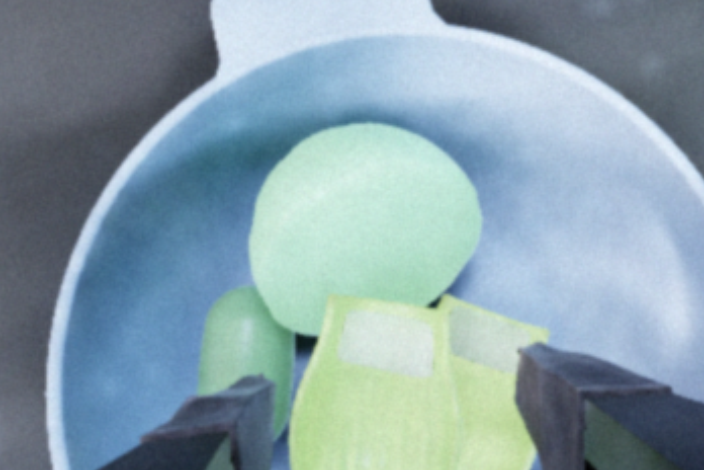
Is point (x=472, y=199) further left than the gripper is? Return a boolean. False
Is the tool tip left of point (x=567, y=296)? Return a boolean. True
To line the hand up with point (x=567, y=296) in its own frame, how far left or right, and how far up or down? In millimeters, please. Right 41 millimeters / down 11 millimeters.
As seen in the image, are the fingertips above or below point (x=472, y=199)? Below.
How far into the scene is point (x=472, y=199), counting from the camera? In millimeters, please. 167 millimeters.
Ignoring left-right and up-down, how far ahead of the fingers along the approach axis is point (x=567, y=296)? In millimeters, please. 43 millimeters.
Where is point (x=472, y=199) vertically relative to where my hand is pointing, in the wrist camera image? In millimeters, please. Up 19 millimeters.
